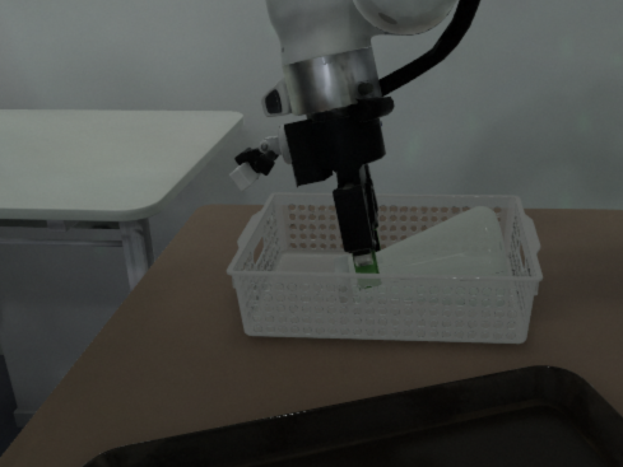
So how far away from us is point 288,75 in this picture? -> about 697mm
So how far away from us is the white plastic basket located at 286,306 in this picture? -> about 700mm
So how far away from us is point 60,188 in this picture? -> about 1150mm
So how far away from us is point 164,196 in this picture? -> about 1103mm
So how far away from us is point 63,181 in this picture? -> about 1182mm
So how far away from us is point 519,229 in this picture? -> about 780mm
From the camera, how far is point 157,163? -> about 1246mm
